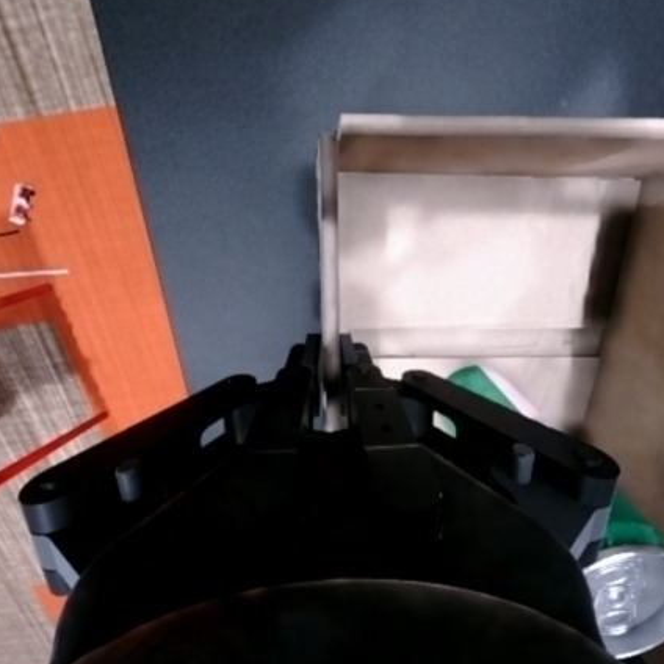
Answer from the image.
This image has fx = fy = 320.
Tell me by how much the point at (389, 116) is farther from the camera than the point at (110, 609).
(a) 39 mm (b) 11 mm (c) 21 mm
a
Farther one, the point at (541, 321) or the point at (276, 617)?
(a) the point at (541, 321) (b) the point at (276, 617)
a
distance the point at (110, 609) and the point at (389, 116)
(a) 121 mm (b) 312 mm (c) 76 mm (d) 195 mm
a
From the camera's point of view, is the point at (458, 113) more than 130 mm away?
(a) No (b) Yes
b
